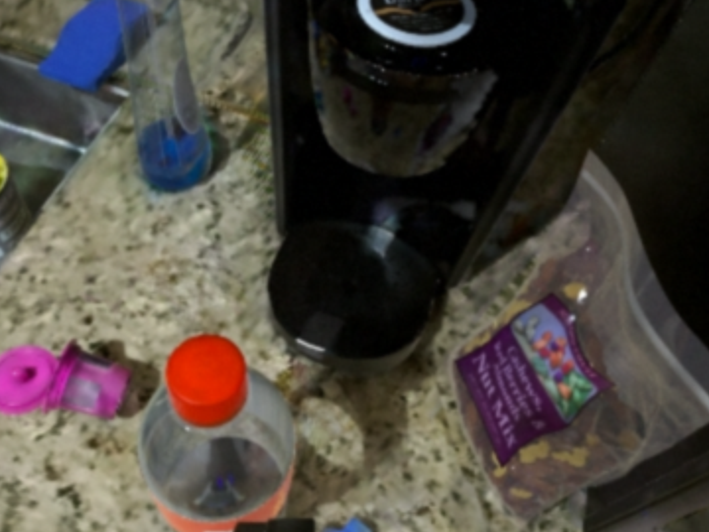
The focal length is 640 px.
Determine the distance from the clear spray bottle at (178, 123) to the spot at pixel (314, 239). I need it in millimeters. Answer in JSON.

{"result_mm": 138}

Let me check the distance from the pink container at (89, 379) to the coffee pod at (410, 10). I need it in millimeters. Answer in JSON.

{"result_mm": 295}

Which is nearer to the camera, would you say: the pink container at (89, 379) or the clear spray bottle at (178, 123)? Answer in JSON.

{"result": "pink container"}

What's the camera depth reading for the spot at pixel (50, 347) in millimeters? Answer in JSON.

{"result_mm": 456}

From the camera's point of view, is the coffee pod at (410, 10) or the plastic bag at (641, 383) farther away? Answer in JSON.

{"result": "plastic bag"}

